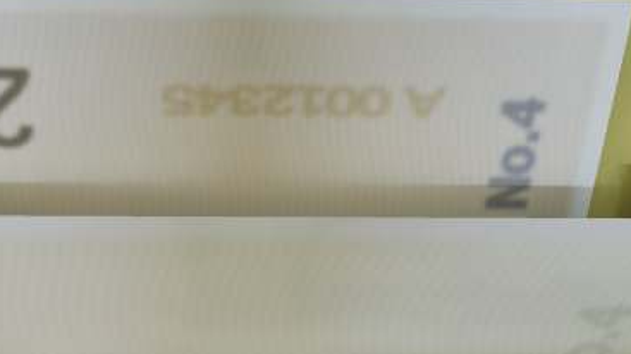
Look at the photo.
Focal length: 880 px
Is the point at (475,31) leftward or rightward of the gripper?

Right.

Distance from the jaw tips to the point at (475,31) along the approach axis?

About 0.6 cm.

